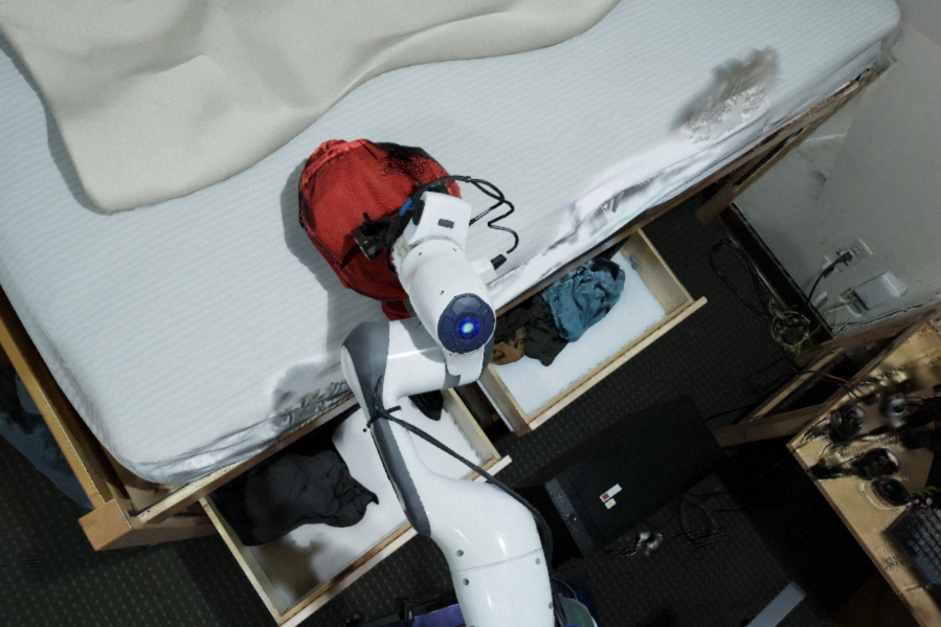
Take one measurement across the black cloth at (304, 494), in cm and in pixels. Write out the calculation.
True size ≈ 29.3 cm
Edges: (225, 520), (354, 478)
Size in pixels = √((354 − 225)² + (520 − 478)²) = 136 px
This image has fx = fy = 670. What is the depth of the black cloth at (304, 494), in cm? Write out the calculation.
Distance = focal length × true size ÷ size in pixels = 670 × 29.3 ÷ 136 = 144.3 cm
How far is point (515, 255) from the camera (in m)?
1.257
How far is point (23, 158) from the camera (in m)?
1.077
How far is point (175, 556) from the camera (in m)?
2.005
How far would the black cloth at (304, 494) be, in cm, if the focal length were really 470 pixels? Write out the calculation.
Distance = focal length × true size ÷ size in pixels = 470 × 29.3 ÷ 136 = 101.3 cm
